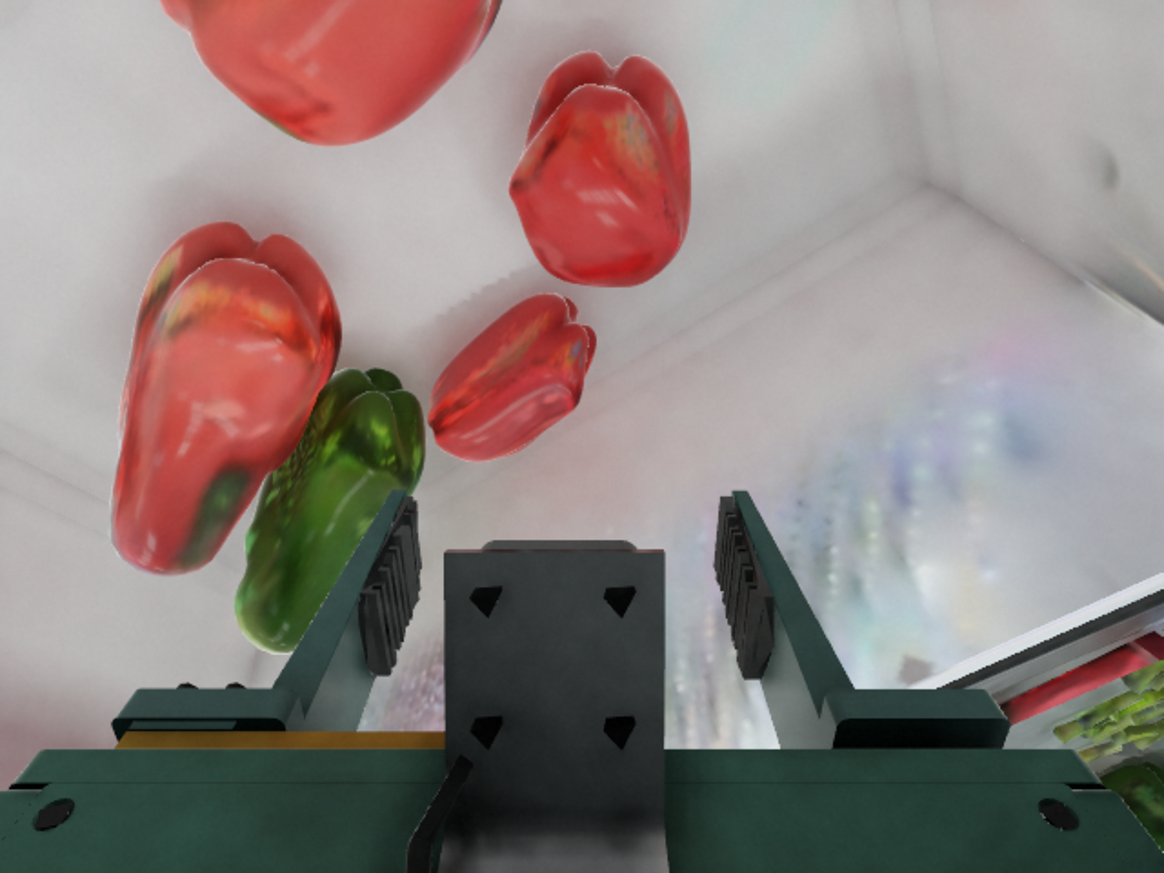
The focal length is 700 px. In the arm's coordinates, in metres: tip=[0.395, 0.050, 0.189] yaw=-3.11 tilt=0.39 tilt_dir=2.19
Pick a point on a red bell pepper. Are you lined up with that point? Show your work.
Red bell pepper: pixel (584, 206)
Spot straight below the gripper: (482, 208)
Gap right in the image ≈ 0.033 m
Gap up in the image ≈ 0.030 m
Image right, in the arm's axes = (cos(yaw), sin(yaw)) = (cos(-3.11), sin(-3.11)) = (-1.000, -0.032)
Image up, in the arm's axes = (-sin(yaw), cos(yaw)) = (0.032, -1.000)
Move = gap right × image right + gap up × image up = 0.033 × (-1.000, -0.032) + 0.030 × (0.032, -1.000) = (-0.032, -0.031) m
New position = tip + move = (0.395, 0.050) + (-0.032, -0.031) = (0.363, 0.019) m
Length of the move = √((-0.032)² + (-0.031)²) = 0.045 m
Lined up (within 0.02 m)? 0.045 ≥ 0.02, so no
